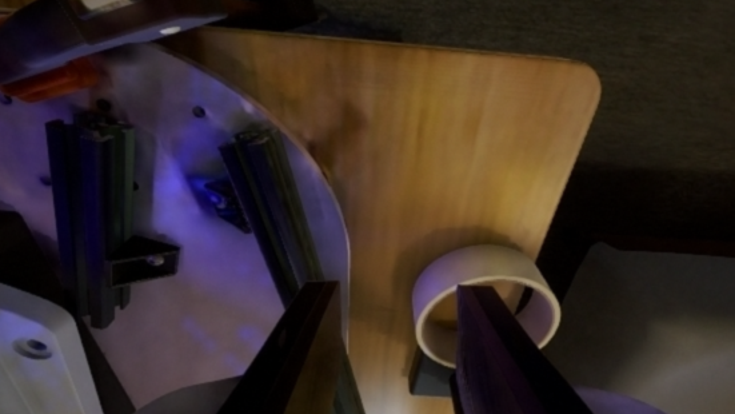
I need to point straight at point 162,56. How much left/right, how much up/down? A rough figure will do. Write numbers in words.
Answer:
left: ten centimetres, then up: eight centimetres
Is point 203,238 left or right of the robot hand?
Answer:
left
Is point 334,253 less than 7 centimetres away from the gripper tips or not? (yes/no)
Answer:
no
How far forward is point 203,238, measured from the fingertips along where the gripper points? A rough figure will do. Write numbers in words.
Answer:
ten centimetres
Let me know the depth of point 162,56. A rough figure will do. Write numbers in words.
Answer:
twelve centimetres
